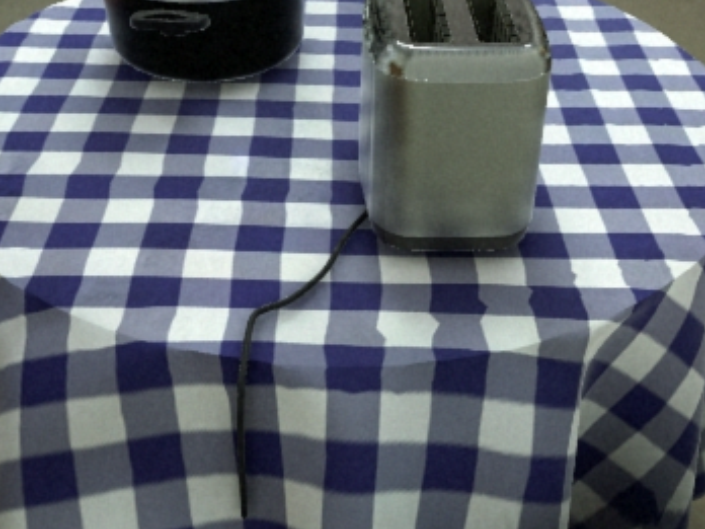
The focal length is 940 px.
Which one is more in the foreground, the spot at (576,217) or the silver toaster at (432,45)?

silver toaster at (432,45)

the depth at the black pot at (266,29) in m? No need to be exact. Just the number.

1.08

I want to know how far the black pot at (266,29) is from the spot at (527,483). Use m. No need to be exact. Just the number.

0.60

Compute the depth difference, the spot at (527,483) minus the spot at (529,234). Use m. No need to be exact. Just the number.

-0.12

